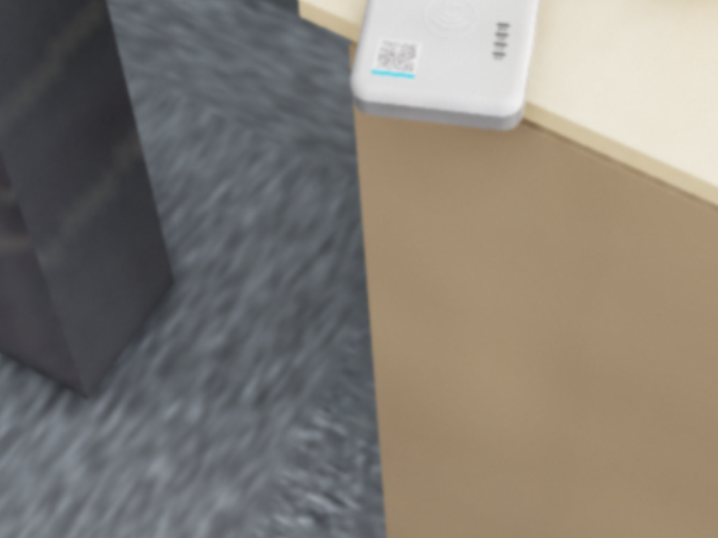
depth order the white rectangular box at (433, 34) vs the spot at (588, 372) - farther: the spot at (588, 372)
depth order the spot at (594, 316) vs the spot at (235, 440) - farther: the spot at (235, 440)
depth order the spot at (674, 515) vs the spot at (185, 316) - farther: the spot at (185, 316)
